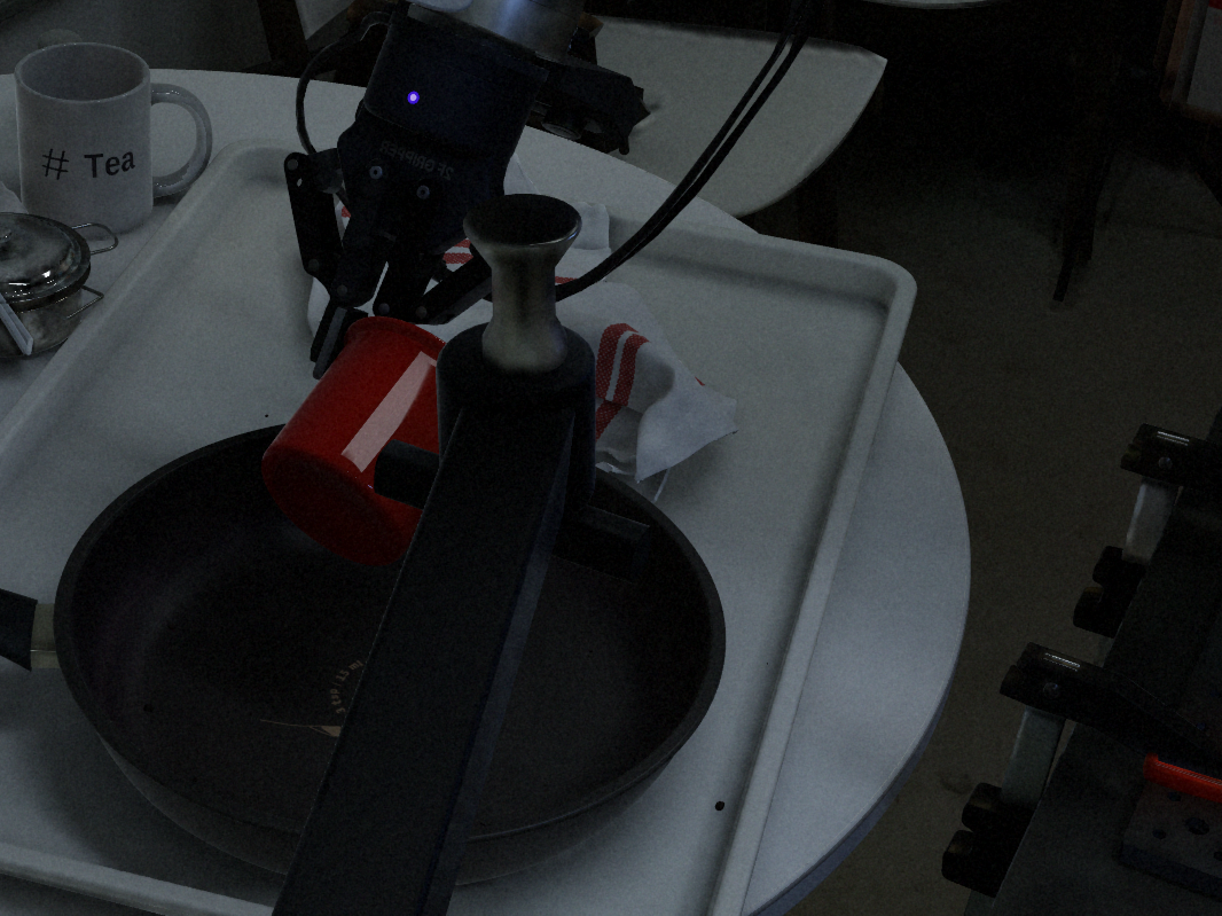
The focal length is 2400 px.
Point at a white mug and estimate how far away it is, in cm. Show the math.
Position in the image: (65, 103)
Endpoints: (18, 142), (211, 131)
Span in pixels = √((211 − 18)² + (142 − 131)²) = 193 px
Real span ≈ 12.0 cm
Depth = focal length × real span / span in pixels = 2400 × 12.0 / 193 = 149.2 cm
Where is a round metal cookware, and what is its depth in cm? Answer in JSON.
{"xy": [42, 298], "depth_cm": 136.3}
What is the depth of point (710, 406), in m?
1.271
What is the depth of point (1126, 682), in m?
1.013
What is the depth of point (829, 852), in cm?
110.2
